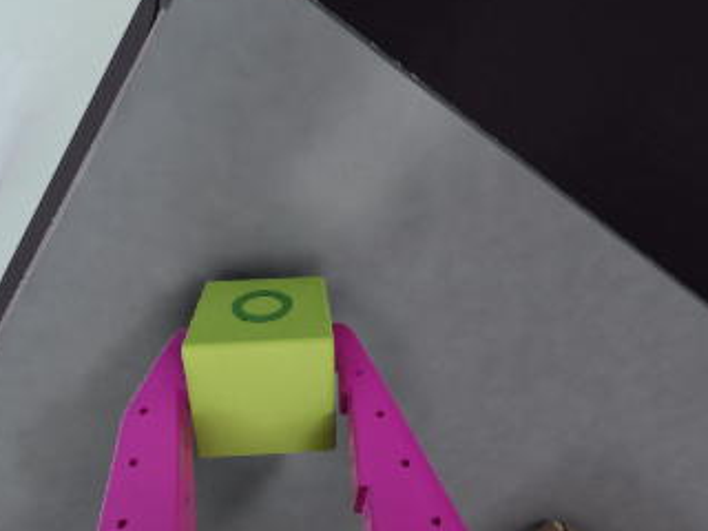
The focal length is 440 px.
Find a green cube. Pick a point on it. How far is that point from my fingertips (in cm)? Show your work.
Where the fingertips would meet: pixel (274, 330), depth ~ 11.2 cm
Green cube: pixel (271, 392), depth ~ 9.3 cm
Forward = object depth - fingertip depth = 9.3 - 11.2 = -1.9 cm
Right of the fingertips ~ 0.1 cm
Down from the fingertips ~ 0.9 cm
Distance = sqrt(forward**2 + right**2 + down**2) = sqrt((-1.9)**2 + 0.1**2 + 0.9**2) = 2.1 cm
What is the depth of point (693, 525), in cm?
16.9
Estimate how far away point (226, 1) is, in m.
0.103
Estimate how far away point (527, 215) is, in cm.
12.4
